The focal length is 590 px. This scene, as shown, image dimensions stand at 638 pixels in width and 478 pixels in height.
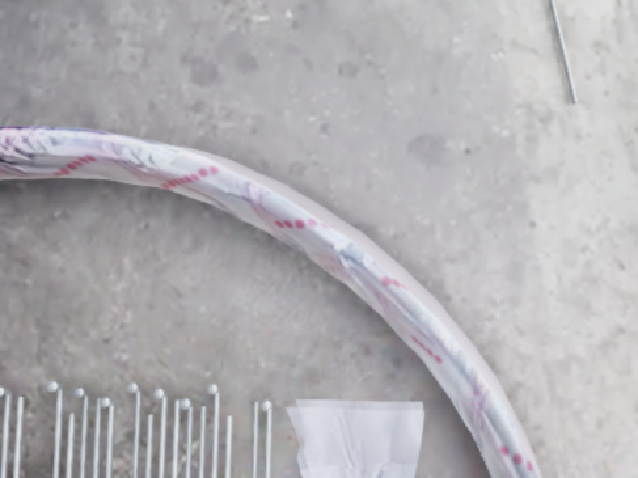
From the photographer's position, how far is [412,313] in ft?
0.754

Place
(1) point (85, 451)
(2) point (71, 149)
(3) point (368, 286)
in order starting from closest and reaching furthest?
(3) point (368, 286), (2) point (71, 149), (1) point (85, 451)

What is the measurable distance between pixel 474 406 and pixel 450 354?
0.023 m

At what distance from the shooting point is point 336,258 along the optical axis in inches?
9.41

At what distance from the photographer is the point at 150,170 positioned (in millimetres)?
259

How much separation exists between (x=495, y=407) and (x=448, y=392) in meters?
0.023

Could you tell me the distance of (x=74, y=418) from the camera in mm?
305

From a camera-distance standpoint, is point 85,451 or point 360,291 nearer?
point 360,291

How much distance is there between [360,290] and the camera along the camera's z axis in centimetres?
24.7

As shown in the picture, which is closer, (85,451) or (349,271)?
(349,271)

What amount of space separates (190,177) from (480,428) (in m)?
0.155

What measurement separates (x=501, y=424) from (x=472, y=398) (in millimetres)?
15

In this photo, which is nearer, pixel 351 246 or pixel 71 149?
pixel 351 246

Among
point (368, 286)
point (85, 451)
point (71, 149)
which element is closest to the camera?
point (368, 286)

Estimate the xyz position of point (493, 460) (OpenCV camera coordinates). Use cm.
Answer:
(7.2, 9.1, 23.3)

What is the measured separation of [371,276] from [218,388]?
0.099 m

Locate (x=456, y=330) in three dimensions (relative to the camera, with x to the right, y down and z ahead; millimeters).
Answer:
(63, 41, 258)

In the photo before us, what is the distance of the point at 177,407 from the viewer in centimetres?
29.4

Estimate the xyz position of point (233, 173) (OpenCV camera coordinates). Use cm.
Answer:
(-3.2, -2.6, 24.8)

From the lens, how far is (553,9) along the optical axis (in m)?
0.264

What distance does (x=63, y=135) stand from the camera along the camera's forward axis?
25.9cm

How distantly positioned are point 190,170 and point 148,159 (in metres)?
0.018

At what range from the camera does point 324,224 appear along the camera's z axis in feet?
0.792
